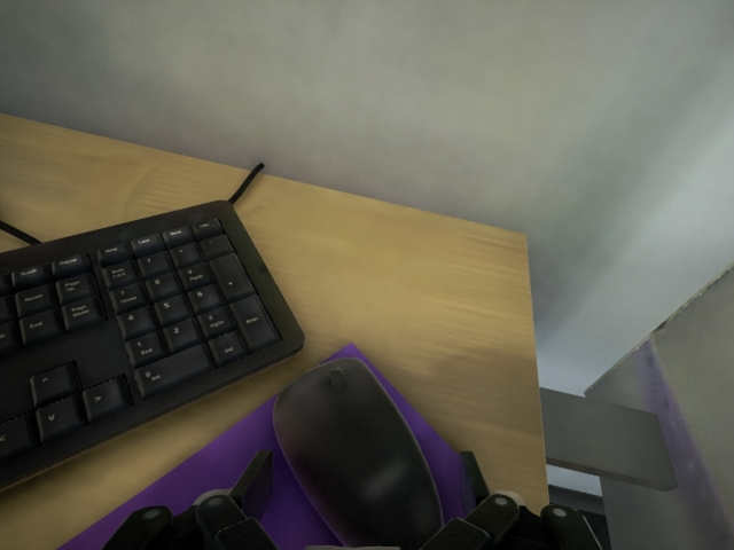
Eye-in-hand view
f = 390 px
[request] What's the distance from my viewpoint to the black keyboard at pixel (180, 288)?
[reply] 25.4 centimetres
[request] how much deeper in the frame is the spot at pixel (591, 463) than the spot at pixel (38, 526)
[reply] 6.7 centimetres
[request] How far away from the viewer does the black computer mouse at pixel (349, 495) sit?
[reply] 17.5 centimetres
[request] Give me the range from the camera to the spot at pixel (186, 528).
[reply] 13.7 centimetres
